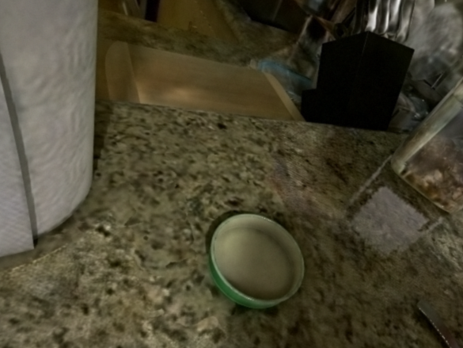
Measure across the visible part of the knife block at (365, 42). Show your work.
True span ≈ 15.7 cm
Edges: (332, 31), (411, 58)
Span in the image = √((411 - 332)² + (58 - 31)²) = 83 px
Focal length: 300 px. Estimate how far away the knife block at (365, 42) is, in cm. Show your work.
Distance = focal length × true span / span in the image = 300 × 15.7 / 83 = 56.7 cm
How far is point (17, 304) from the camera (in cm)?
15.9
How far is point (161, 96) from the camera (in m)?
0.479
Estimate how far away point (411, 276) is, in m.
0.303
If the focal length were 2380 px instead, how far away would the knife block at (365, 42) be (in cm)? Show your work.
Distance = focal length × true span / span in the image = 2380 × 15.7 / 83 = 450.2 cm
